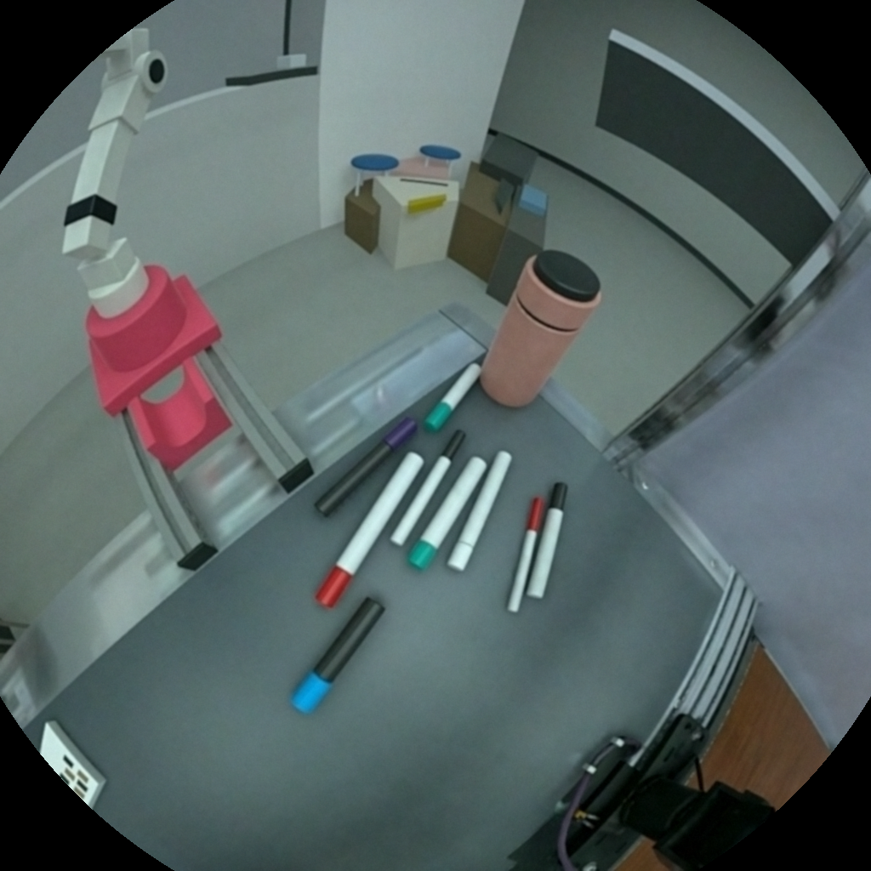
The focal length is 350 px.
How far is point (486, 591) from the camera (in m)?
0.264
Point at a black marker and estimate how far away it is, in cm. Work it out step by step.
Location: (370, 459)
Opposite edges: (319, 512), (414, 420)
Size in pixels = sqrt((414 - 319)^2 + (512 - 420)^2) = 132 px
Physical size ≈ 11.3 cm
Depth = focal length * physical size / size in pixels = 350 * 11.3 / 132 = 30.0 cm
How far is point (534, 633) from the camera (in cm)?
25.2
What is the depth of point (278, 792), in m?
0.153
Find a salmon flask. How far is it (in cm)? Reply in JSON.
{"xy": [532, 310], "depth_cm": 24.7}
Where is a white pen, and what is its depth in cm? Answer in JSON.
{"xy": [456, 440], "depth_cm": 31.1}
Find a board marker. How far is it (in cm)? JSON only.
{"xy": [556, 498], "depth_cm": 29.8}
